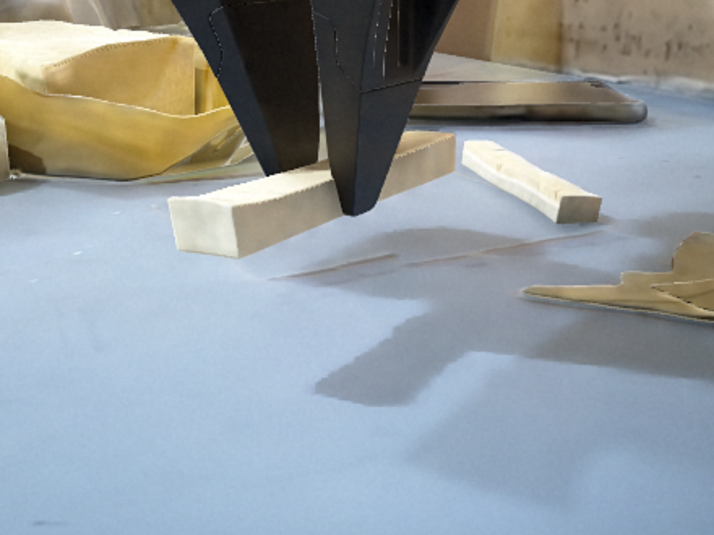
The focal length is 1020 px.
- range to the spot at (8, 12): 57.9 centimeters
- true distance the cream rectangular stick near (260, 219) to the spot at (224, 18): 4.9 centimeters
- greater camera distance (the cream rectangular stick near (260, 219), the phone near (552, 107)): the phone
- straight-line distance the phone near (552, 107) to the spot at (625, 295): 26.7 centimeters
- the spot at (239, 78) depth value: 23.8 centimeters
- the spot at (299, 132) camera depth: 25.3 centimeters
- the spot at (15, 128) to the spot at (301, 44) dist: 22.7 centimeters
